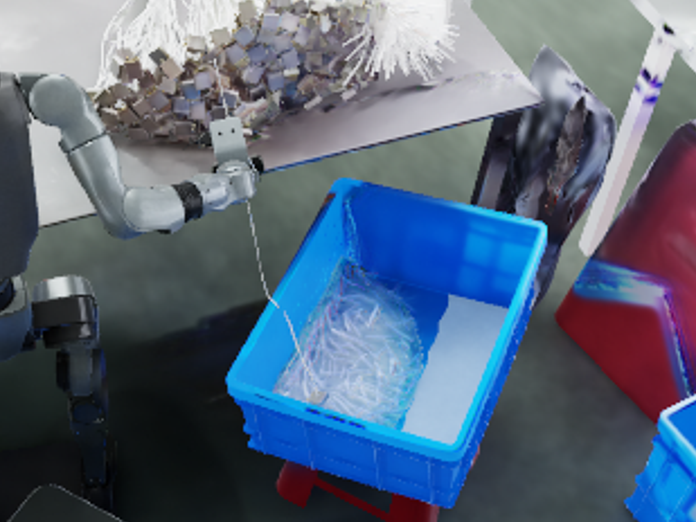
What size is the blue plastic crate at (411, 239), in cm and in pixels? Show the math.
Physical size ≈ 55.4 cm
Opposite edges: (337, 474), (426, 196)
Apparent size = √((426 - 337)² + (474 - 196)²) = 292 px
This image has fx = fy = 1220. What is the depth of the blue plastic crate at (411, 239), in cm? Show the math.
Distance from the camera = focal length · physical size / apparent size = 1220 · 55.4 / 292 = 231.5 cm
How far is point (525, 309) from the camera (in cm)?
230.0
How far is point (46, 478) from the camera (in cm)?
247.8
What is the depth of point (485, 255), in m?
2.321
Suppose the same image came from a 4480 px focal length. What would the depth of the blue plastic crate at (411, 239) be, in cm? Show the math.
Distance from the camera = focal length · physical size / apparent size = 4480 · 55.4 / 292 = 850.0 cm
